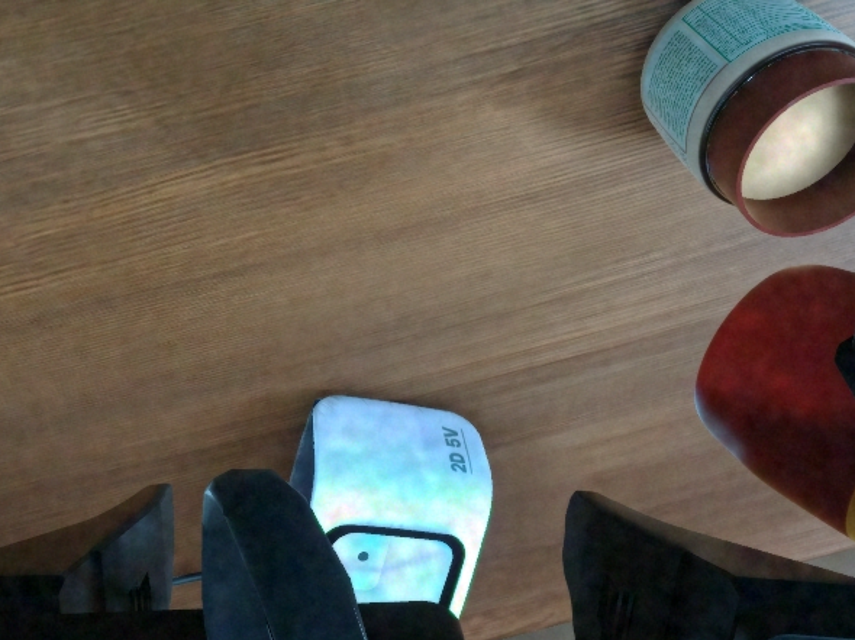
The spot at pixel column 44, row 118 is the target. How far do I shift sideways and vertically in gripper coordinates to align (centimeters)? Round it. It's 12 cm left and 6 cm up.
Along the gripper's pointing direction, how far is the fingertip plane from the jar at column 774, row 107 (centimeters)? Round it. 14 cm more.
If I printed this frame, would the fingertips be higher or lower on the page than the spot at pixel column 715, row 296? In the frame, the fingertips appear lower than the spot at pixel column 715, row 296.
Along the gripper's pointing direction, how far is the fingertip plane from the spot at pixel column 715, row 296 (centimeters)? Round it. 26 cm more.
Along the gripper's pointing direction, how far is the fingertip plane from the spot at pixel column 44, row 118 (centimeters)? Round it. 19 cm more.
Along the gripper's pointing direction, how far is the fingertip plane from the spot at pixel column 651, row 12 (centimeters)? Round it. 21 cm more.
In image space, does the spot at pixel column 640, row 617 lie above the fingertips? No.
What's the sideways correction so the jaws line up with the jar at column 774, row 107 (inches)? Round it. Looks like 5 in right.
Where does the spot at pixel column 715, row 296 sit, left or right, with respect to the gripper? Confirmed: right.
